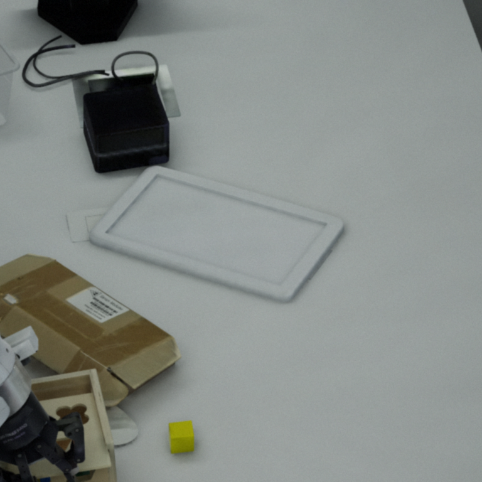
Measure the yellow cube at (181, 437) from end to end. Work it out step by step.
True span ≈ 4.0 cm
Edge pixels: (179, 421), (183, 452)
Apparent span = √((183 − 179)² + (452 − 421)²) = 31 px
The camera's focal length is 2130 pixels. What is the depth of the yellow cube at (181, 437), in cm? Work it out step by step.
Distance from the camera = focal length × true span ÷ apparent span = 2130 × 4.0 ÷ 31 = 274.8 cm
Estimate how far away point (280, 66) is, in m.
3.48
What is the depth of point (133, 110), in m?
3.27
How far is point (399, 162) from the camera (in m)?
3.27
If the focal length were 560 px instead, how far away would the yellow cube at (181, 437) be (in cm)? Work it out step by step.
Distance from the camera = focal length × true span ÷ apparent span = 560 × 4.0 ÷ 31 = 72.3 cm
